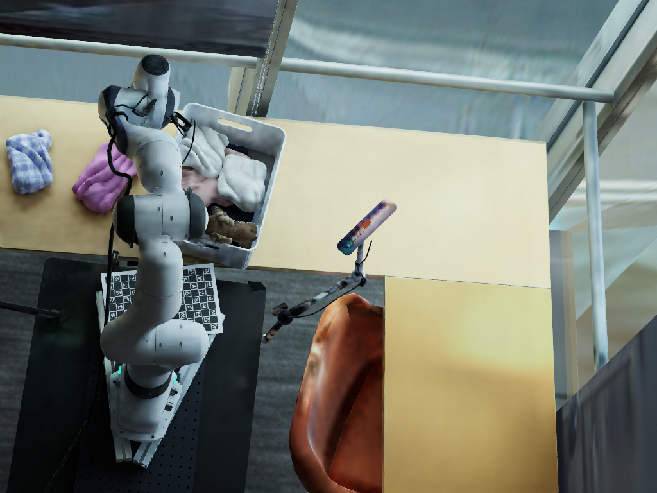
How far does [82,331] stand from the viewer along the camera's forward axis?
14.142 feet

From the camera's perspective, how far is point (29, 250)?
4.38 m

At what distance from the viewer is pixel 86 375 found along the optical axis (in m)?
4.27

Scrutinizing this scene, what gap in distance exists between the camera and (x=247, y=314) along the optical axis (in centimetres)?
439.9

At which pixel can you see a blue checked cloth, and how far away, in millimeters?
[34, 151], 4434 millimeters

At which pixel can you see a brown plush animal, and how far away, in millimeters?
(222, 226), 4310 millimeters

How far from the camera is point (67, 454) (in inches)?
162.54

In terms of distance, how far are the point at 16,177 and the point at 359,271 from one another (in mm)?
994

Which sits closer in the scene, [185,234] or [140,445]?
[185,234]

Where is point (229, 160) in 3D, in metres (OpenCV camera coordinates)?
(-0.272, -0.237, 4.470)

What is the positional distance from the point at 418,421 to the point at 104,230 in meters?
1.00

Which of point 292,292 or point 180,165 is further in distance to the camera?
point 292,292

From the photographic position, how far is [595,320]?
437.8 centimetres

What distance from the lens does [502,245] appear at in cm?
461.5

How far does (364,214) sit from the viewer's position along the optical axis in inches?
180.37

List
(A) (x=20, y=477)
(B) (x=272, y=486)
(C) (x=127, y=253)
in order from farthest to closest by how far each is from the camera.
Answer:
1. (B) (x=272, y=486)
2. (C) (x=127, y=253)
3. (A) (x=20, y=477)

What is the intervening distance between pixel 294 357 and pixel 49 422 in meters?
1.16

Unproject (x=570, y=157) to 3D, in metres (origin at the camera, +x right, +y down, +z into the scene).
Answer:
(0.749, -0.275, 5.035)

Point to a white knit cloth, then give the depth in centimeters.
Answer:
[248,182], 442.8 centimeters

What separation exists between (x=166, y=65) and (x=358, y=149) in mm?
817
